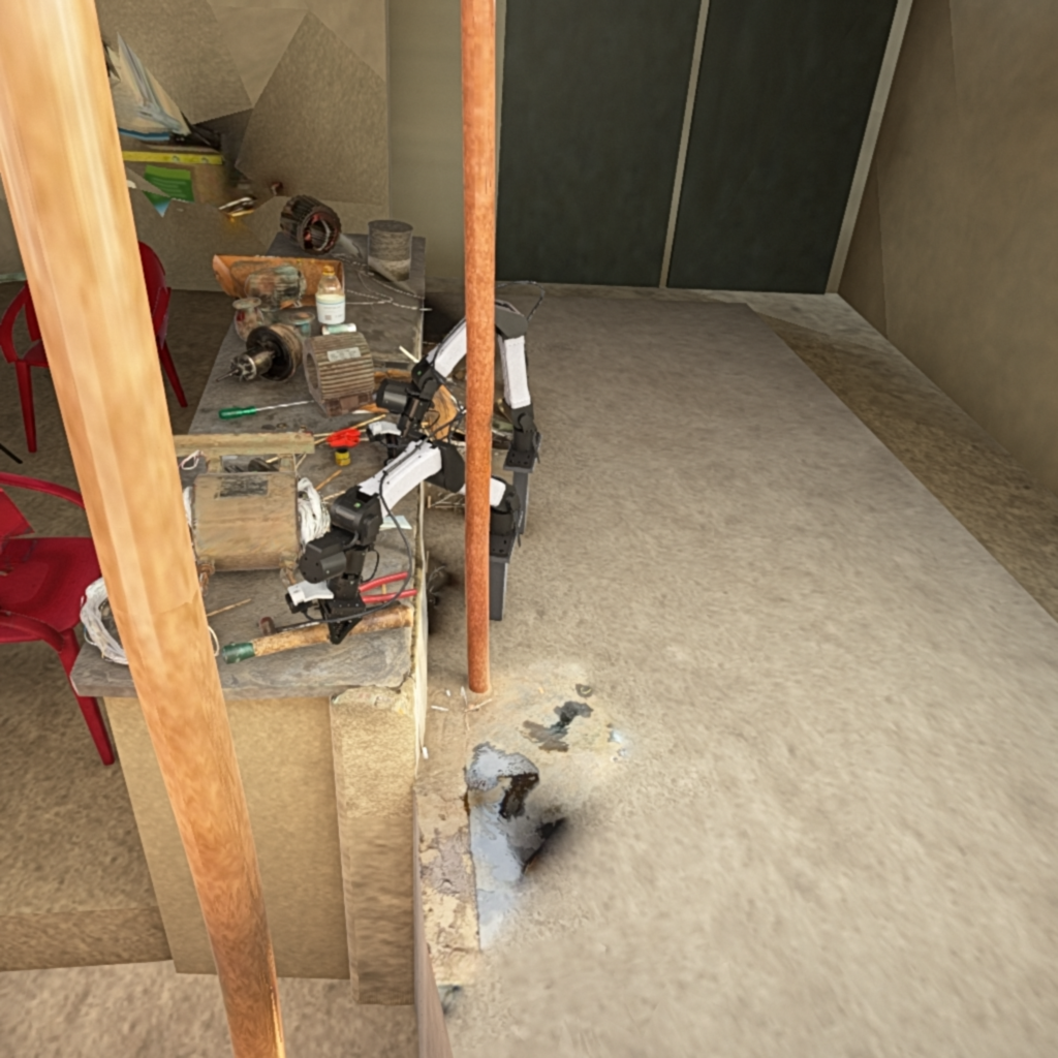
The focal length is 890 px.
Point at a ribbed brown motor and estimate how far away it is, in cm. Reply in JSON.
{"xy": [334, 386], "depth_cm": 250.1}
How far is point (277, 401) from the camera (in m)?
2.606
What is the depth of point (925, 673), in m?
2.165
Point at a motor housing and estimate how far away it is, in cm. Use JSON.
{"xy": [251, 529], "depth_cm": 178.2}
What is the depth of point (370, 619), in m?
1.687
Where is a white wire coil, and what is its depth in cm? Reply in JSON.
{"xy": [93, 618], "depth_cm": 168.5}
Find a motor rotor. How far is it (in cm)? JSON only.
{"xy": [266, 361], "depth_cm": 259.8}
